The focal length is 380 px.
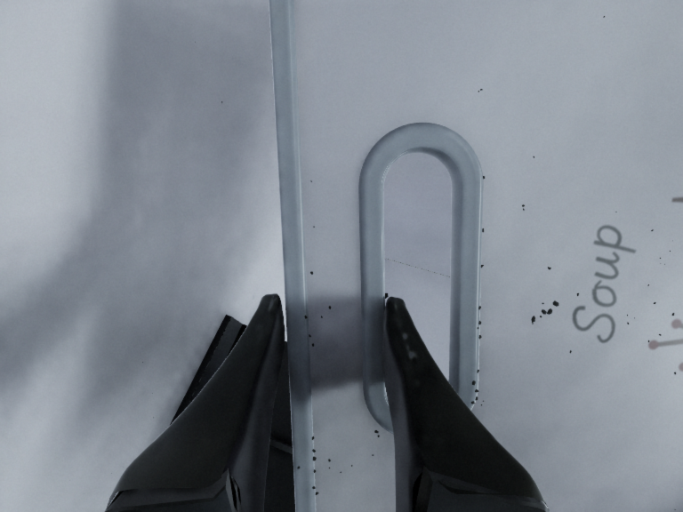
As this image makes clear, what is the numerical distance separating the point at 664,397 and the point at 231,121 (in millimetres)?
259

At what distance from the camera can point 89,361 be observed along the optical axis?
0.642 ft

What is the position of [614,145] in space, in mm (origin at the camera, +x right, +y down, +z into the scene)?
(89, -36, 123)

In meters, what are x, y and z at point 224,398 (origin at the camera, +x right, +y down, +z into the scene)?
(-0.029, 0.036, 0.095)

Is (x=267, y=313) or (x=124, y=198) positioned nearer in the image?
(x=267, y=313)

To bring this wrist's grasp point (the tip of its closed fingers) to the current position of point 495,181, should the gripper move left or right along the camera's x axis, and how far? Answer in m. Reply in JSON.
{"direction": "right", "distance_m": 0.053}

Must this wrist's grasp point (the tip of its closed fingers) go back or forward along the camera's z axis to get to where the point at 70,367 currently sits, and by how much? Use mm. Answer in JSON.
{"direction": "forward", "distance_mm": 46}

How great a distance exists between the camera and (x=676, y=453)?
0.456 feet

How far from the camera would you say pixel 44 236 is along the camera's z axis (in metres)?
0.15

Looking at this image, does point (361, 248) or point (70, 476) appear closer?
point (361, 248)

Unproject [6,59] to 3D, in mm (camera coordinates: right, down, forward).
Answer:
(-107, -63, 121)

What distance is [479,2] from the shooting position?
0.12 metres

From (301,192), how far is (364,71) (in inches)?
1.70

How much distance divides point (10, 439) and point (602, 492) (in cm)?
24.6

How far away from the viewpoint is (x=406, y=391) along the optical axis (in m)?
0.10

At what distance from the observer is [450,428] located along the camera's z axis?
0.09 meters

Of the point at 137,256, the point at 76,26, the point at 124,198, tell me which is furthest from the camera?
the point at 137,256

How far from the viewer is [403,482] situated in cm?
9.3

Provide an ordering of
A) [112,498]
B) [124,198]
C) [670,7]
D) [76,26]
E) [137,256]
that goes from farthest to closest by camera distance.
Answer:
[137,256] > [124,198] > [76,26] > [670,7] > [112,498]

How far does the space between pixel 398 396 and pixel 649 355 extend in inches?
3.82

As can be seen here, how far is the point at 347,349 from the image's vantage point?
134mm

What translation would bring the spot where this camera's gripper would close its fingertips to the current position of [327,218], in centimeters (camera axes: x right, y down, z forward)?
(-0.2, -3.3, -1.3)

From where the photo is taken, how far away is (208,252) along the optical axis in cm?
27.1

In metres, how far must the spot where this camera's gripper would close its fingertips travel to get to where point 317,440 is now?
0.05

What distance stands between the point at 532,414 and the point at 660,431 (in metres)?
0.05

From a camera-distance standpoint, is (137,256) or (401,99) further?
(137,256)

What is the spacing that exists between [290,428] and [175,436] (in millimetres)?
256
